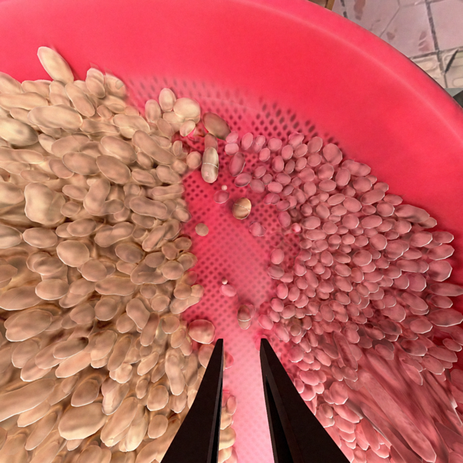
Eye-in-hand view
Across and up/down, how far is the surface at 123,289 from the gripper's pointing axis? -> Move the gripper 8.3 cm to the left and 1.8 cm up.
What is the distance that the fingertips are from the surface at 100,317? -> Roughly 9.5 cm.
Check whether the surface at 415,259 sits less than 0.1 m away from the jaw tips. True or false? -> false
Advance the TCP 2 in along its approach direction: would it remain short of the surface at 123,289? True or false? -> false
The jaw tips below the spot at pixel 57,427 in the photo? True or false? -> False.
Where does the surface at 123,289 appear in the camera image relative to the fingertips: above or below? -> In the camera image, the surface at 123,289 is above the fingertips.
